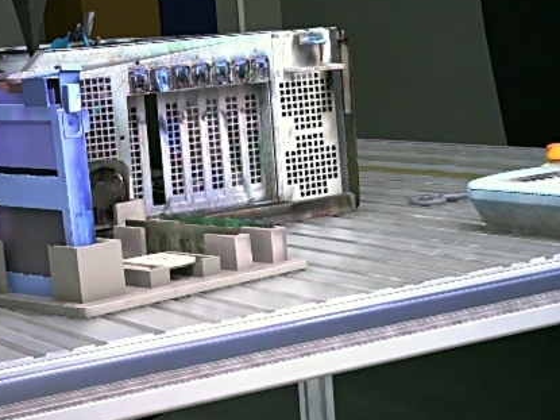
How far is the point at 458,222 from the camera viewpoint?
4.349 feet

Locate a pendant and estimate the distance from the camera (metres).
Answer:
(555, 205), 1.187 metres

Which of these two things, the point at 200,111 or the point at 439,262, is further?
the point at 200,111

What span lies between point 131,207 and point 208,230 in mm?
131

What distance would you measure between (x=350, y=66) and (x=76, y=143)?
44.7 cm

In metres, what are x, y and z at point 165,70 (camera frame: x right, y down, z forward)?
(-0.099, -0.119, 1.326)

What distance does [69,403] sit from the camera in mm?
891

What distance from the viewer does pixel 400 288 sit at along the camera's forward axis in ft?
3.42

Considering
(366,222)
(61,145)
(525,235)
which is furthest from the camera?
(366,222)

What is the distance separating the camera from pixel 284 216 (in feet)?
4.58

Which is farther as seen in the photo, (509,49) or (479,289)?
(509,49)

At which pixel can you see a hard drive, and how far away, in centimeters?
(41, 203), 104.9 centimeters

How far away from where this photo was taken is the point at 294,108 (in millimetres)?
1404

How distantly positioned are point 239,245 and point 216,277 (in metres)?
0.04

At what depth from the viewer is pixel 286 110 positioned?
1.40 metres

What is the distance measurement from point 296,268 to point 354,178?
12.18 inches

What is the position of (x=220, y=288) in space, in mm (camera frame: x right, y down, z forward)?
(-42, 55, 1092)

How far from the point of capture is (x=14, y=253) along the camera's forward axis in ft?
3.58

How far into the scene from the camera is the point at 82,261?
1022 millimetres
